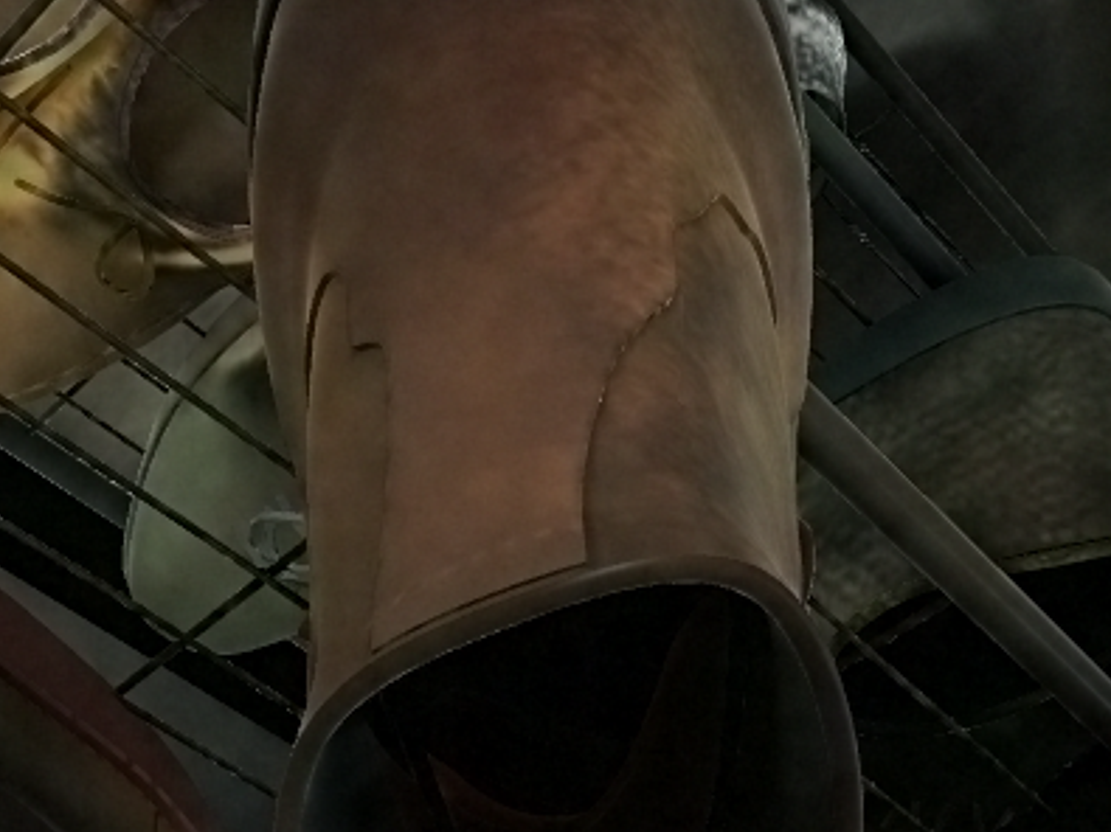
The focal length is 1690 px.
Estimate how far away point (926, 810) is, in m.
0.621
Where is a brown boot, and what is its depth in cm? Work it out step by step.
Location: (566, 46)
Opposite edges: (298, 493), (795, 474)
Size in the image = √((795 − 298)² + (493 − 474)²) = 497 px
Actual size ≈ 6.6 cm
Depth = focal length × actual size / size in the image = 1690 × 6.6 / 497 = 22.4 cm
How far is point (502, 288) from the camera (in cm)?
18.9
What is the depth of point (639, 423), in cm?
16.7
